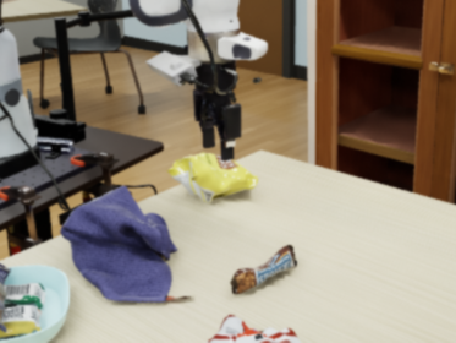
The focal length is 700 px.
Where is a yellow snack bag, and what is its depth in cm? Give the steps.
Position in the image: (196, 180)
Opposite edges: (178, 160), (238, 191)
Size in pixels = sqrt((238 - 178)**2 + (191 - 160)**2) = 68 px
Real size ~ 12.8 cm
Distance from the camera = focal length * real size / size in pixels = 700 * 12.8 / 68 = 131.8 cm
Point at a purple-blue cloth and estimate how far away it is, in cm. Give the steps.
Position in the image: (106, 257)
Opposite edges: (81, 275), (169, 235)
Size in pixels = sqrt((169 - 81)**2 + (275 - 235)**2) = 97 px
Real size ~ 14.5 cm
Distance from the camera = focal length * real size / size in pixels = 700 * 14.5 / 97 = 104.6 cm
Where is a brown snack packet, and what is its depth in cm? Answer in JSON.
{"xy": [274, 265], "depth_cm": 102.8}
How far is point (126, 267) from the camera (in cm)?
103.7
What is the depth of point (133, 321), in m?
0.940
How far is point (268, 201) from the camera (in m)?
1.300
